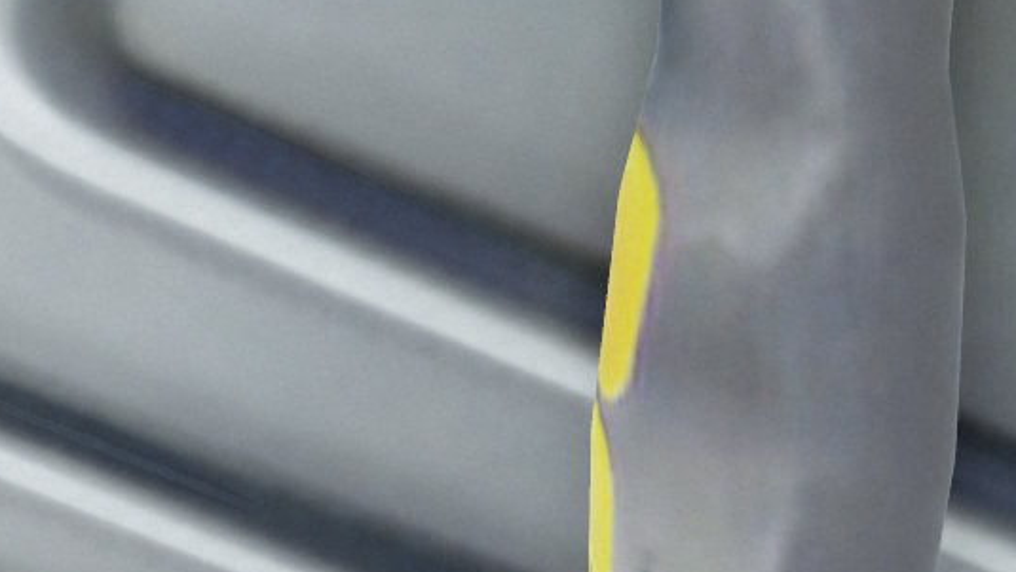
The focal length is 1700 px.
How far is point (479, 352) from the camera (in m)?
0.170
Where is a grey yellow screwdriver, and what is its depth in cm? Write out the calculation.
Pixel: (758, 470)
Edge pixels: (638, 123), (956, 139)
Size in pixels = sqrt((956 - 638)^2 + (139 - 123)^2) = 318 px
Real size ≈ 2.5 cm
Depth = focal length * real size / size in pixels = 1700 * 2.5 / 318 = 13.4 cm
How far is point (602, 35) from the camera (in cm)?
15.4
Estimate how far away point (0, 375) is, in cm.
18.0
